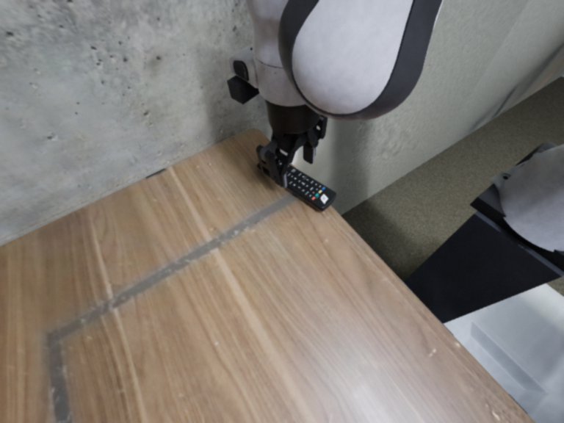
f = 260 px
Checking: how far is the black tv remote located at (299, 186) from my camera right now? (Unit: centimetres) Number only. 47.9
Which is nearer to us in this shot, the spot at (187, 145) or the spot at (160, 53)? spot at (160, 53)
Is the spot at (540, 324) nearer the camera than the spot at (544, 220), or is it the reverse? spot at (544, 220)
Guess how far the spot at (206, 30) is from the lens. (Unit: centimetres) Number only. 43.3
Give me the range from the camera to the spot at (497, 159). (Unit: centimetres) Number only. 159.7
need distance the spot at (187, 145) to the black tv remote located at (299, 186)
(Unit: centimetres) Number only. 27.2
